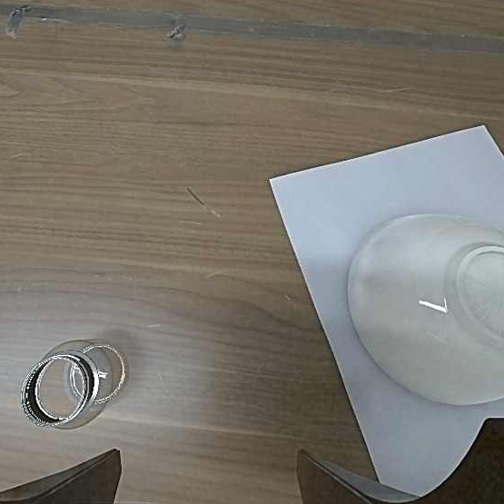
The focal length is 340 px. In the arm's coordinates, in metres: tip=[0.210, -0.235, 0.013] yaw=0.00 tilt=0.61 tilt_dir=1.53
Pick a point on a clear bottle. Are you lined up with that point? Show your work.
Clear bottle: at (88, 396)
Going straight down, the gripper lands at: (207, 402)
Error right in the image ≈ -0.064 m
Error up in the image ≈ 0.016 m
Image right, in the arm's axes = (cos(yaw), sin(yaw)) = (cos(0.00), sin(0.00)) = (1.000, 0.000)
Image up, in the arm's axes = (-sin(yaw), cos(yaw)) = (0.000, 1.000)
Move = error right × image right + error up × image up = -0.064 × (1.000, 0.000) + 0.016 × (0.000, 1.000) = (-0.064, 0.016) m
New position = tip + move = (0.210, -0.235) + (-0.064, 0.016) = (0.146, -0.219) m
Length of the move = √((-0.064)² + 0.016²) = 0.066 m
Lined up (within 0.02 m)? 0.066 ≥ 0.02, so no
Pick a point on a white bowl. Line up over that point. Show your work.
White bowl: at (478, 300)
Going straight down, the gripper lands at: (207, 402)
Error right in the image ≈ 0.163 m
Error up in the image ≈ 0.065 m
Image right, in the arm's axes = (cos(yaw), sin(yaw)) = (cos(0.00), sin(0.00)) = (1.000, 0.000)
Image up, in the arm's axes = (-sin(yaw), cos(yaw)) = (0.000, 1.000)
Move = error right × image right + error up × image up = 0.163 × (1.000, 0.000) + 0.065 × (0.000, 1.000) = (0.163, 0.065) m
New position = tip + move = (0.210, -0.235) + (0.163, 0.065) = (0.373, -0.170) m
Length of the move = √(0.163² + 0.065²) = 0.175 m
Lined up to begin with (within 0.02 m)? 0.175 ≥ 0.02, so no
